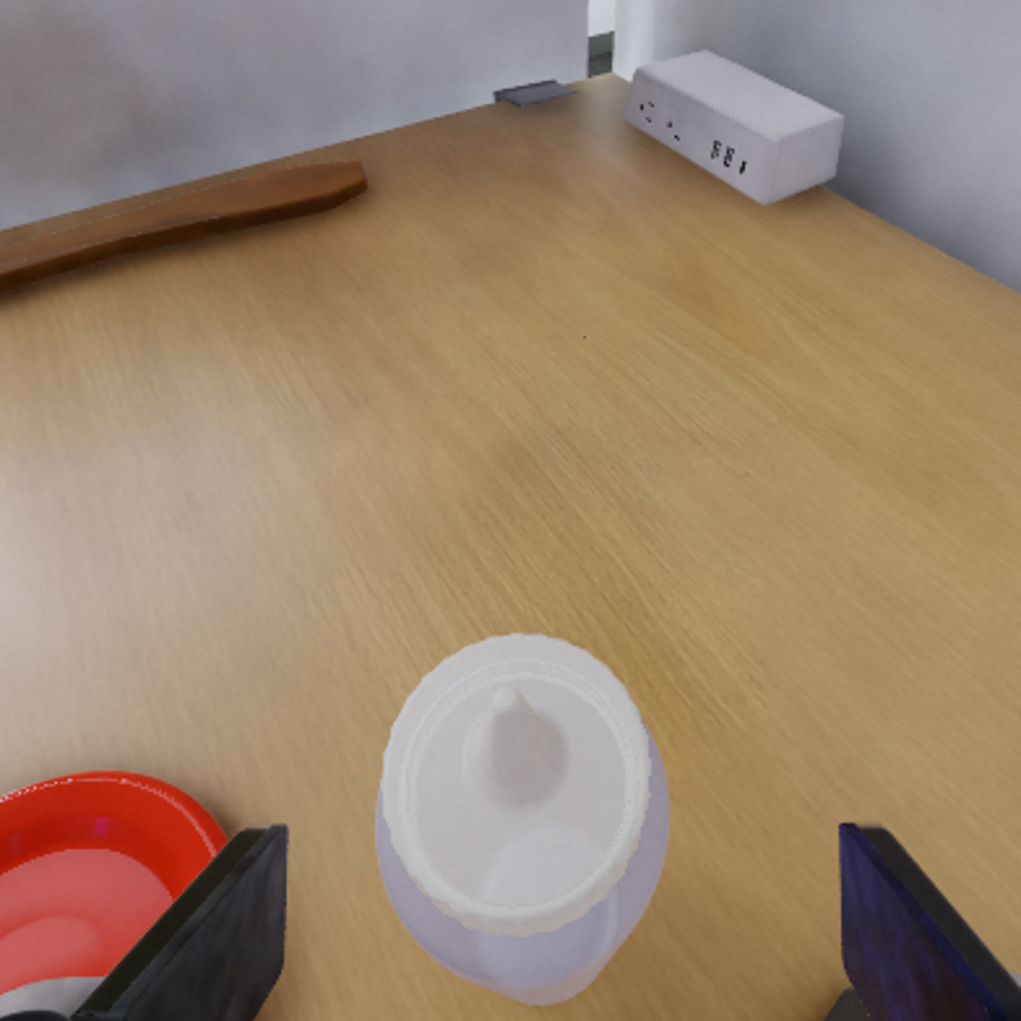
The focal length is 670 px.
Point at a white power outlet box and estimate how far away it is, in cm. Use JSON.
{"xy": [696, 97], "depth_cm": 55.0}
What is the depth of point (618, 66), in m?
0.760
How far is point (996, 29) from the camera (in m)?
0.444
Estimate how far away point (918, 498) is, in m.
0.342
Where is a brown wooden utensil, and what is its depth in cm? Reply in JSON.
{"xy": [334, 178], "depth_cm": 52.7}
